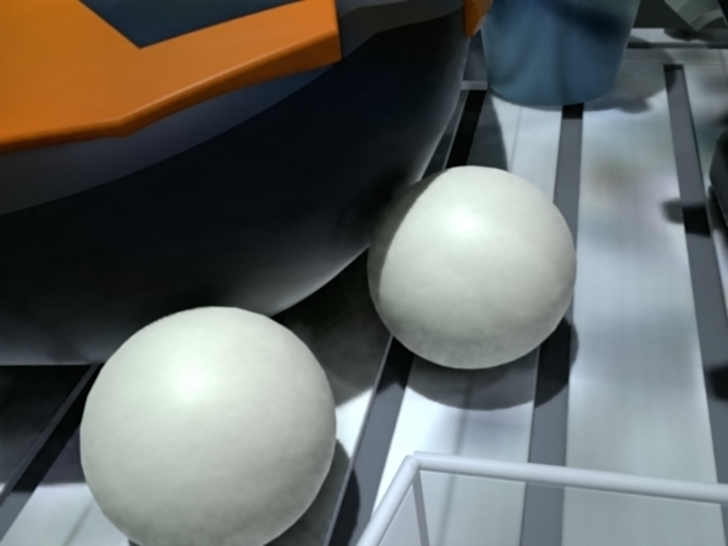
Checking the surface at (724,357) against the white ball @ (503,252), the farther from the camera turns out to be the surface at (724,357).
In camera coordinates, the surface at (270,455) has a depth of 0.15 meters.
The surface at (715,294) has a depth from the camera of 0.24 meters.
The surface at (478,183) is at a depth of 0.19 meters.
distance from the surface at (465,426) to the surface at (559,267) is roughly 0.05 meters
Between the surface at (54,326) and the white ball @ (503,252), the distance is 0.11 meters.
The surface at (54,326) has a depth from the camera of 0.17 meters.
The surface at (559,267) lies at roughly 0.19 meters from the camera.
